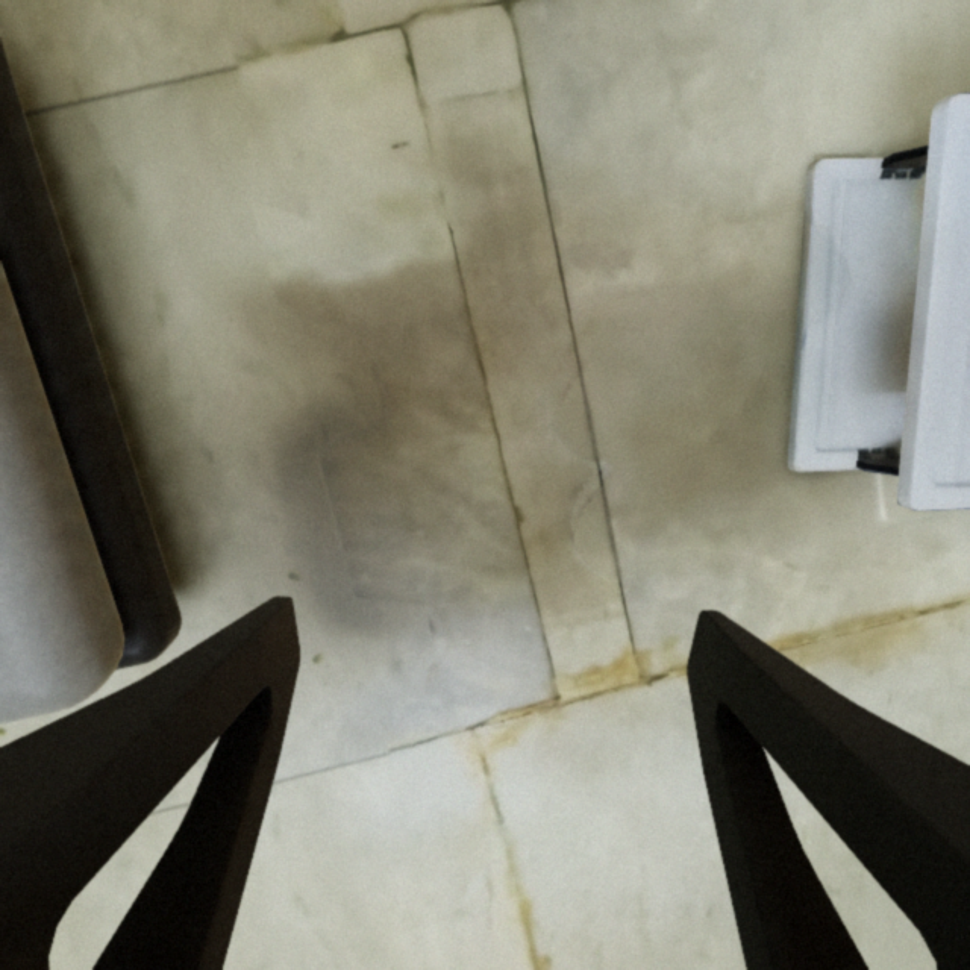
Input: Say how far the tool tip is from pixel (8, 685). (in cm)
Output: 43.5cm
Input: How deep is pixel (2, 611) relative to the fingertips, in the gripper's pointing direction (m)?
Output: 0.222m
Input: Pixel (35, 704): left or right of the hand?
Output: left
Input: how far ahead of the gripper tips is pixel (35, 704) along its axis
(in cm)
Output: 20.7cm
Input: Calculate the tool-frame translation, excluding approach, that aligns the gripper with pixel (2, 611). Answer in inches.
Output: 11.8in to the left / 7.5in down
